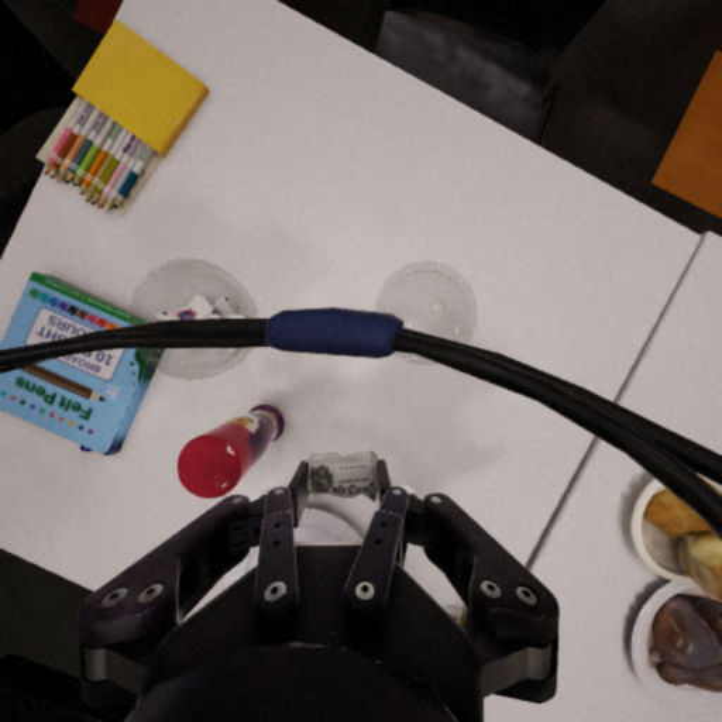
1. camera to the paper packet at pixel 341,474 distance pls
It's roughly 15.8 cm from the lens.
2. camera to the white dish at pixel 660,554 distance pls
It's roughly 31.7 cm from the lens.
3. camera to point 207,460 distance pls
It's roughly 18.6 cm from the lens.
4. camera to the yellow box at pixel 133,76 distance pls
It's roughly 28.1 cm from the lens.
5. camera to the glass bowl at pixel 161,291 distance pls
It's roughly 26.5 cm from the lens.
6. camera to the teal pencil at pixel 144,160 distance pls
It's roughly 28.8 cm from the lens.
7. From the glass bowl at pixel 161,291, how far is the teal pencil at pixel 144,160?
That's roughly 16.7 cm.
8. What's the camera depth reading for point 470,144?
It's roughly 30.0 cm from the lens.
